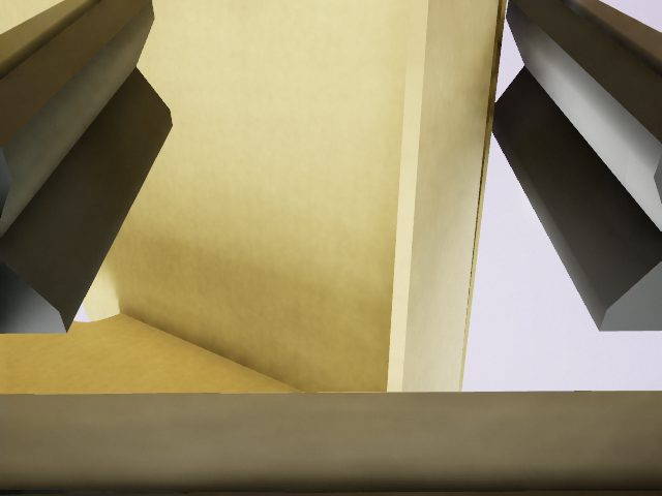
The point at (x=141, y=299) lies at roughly 16.2cm from the camera.
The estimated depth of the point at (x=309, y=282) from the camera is 12.4cm.
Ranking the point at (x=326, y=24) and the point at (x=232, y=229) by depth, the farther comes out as the point at (x=232, y=229).
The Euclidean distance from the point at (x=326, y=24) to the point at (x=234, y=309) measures 6.8cm.
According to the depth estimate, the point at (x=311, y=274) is 12.3cm from the camera.
